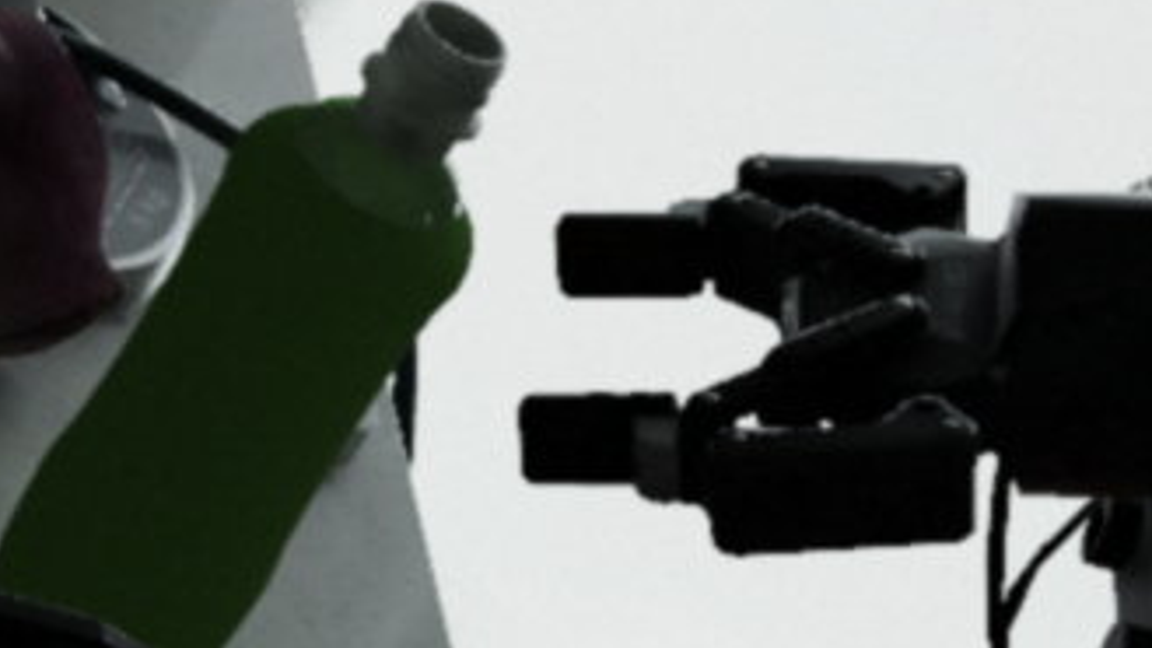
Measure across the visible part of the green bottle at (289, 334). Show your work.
True span: about 5.9 cm
Endpoints: (175, 266), (381, 390)
Span in pixels = sqrt((381 - 175)^2 + (390 - 266)^2) = 240 px
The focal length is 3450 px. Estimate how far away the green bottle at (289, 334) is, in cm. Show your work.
Depth = focal length * true span / span in pixels = 3450 * 5.9 / 240 = 84.8 cm
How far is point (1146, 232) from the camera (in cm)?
79.9
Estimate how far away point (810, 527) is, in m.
0.78
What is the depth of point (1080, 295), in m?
0.79
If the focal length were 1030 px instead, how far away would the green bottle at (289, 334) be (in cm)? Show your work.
Depth = focal length * true span / span in pixels = 1030 * 5.9 / 240 = 25.3 cm
